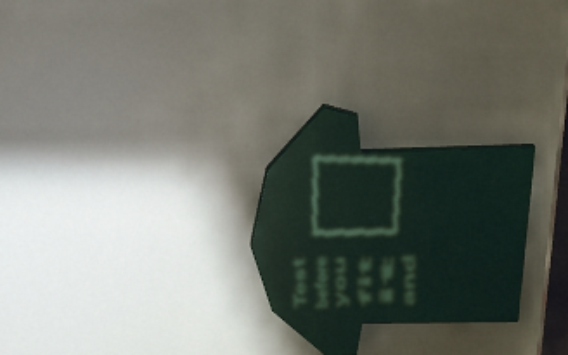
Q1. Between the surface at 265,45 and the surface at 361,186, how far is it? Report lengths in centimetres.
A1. My estimate is 1.9 cm.

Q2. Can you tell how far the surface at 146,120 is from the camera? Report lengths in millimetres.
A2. Estimated at 142 mm.

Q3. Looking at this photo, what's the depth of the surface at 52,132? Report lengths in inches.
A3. About 5.6 in.

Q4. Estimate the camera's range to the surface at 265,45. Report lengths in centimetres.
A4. 13.9 cm from the camera.

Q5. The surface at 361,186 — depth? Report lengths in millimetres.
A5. Somewhere near 145 mm.

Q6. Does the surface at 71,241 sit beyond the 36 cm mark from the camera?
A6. no

